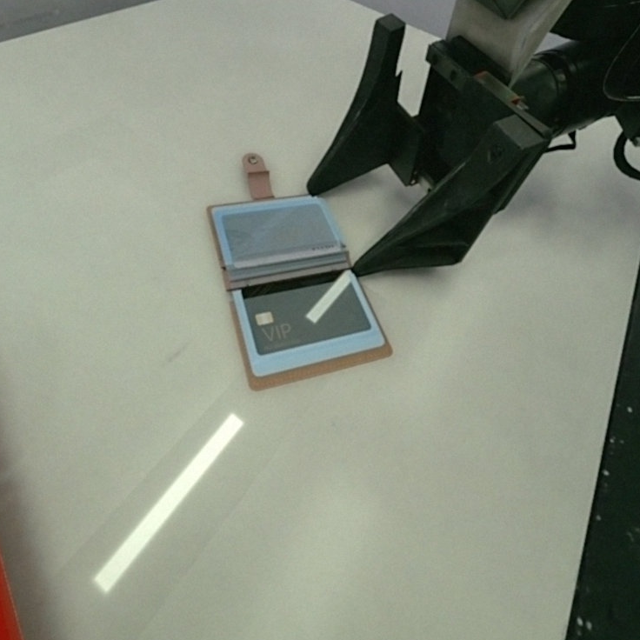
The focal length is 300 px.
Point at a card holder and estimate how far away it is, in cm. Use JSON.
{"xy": [329, 328], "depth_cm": 21.6}
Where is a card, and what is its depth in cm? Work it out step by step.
Location: (310, 251)
Endpoints: (234, 265), (340, 247)
Size in pixels = sqrt((340 - 234)^2 + (265 - 247)^2) = 108 px
Physical size: about 8.5 cm
Depth = focal length * physical size / size in pixels = 300 * 8.5 / 108 = 23.6 cm
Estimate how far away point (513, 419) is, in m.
0.204
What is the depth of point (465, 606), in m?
0.155
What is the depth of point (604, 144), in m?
0.392
